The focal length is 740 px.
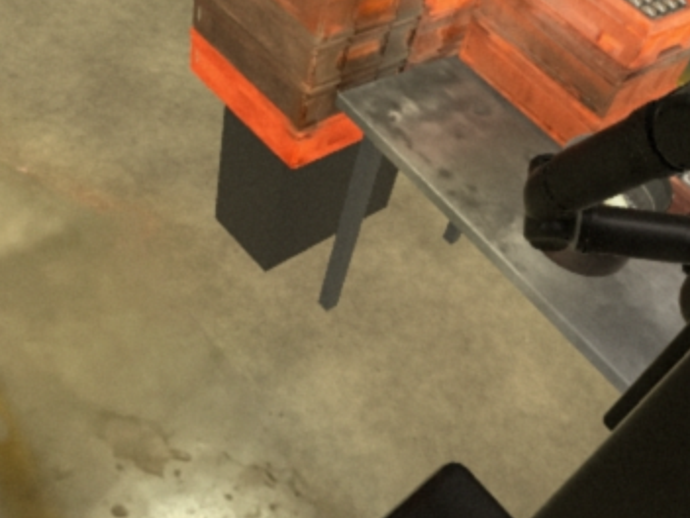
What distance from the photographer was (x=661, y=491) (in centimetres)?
63.1

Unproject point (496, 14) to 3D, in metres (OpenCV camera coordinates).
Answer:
(0.334, -0.538, 1.589)

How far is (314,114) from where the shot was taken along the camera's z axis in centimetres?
159.3

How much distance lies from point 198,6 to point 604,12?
890 mm

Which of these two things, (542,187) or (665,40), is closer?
(542,187)

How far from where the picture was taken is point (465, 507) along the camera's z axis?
1632 millimetres

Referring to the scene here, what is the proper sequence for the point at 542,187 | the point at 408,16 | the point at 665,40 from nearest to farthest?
the point at 542,187 → the point at 665,40 → the point at 408,16

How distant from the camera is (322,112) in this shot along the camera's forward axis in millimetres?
1607

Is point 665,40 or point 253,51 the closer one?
point 665,40

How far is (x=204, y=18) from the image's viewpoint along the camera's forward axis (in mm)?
1691

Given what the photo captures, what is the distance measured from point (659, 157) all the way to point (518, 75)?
847 millimetres

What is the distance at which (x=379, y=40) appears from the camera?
5.097ft

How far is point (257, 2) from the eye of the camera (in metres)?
1.491

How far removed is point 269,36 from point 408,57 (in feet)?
1.091

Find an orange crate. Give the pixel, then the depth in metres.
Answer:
(622, 22), 1.339 metres

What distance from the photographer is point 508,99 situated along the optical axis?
5.379 feet

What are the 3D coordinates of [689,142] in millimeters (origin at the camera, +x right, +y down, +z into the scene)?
(366, -124, 755)

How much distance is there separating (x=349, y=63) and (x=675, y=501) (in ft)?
3.740
